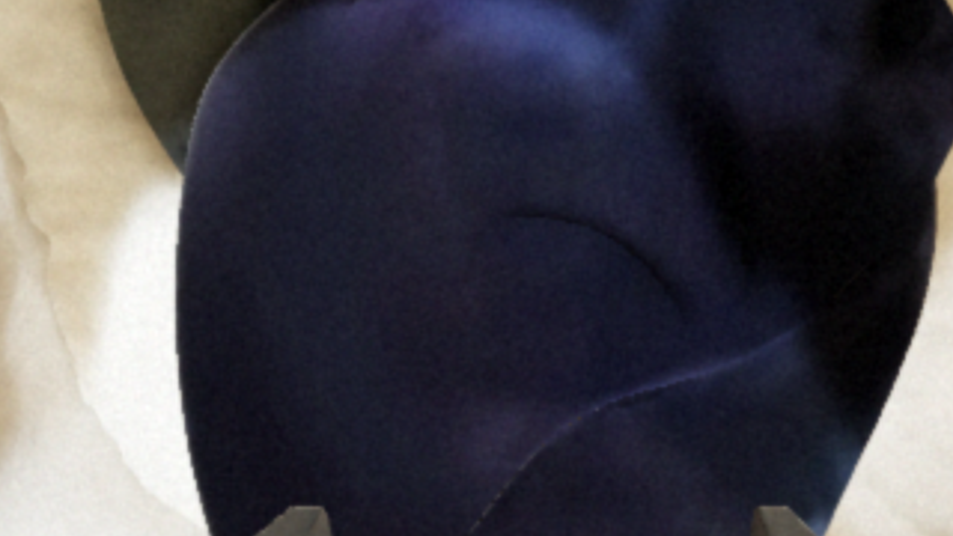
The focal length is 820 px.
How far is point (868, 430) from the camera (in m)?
0.234
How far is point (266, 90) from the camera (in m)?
0.242
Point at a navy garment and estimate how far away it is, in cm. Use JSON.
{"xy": [448, 168], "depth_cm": 21.8}
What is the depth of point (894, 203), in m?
0.223
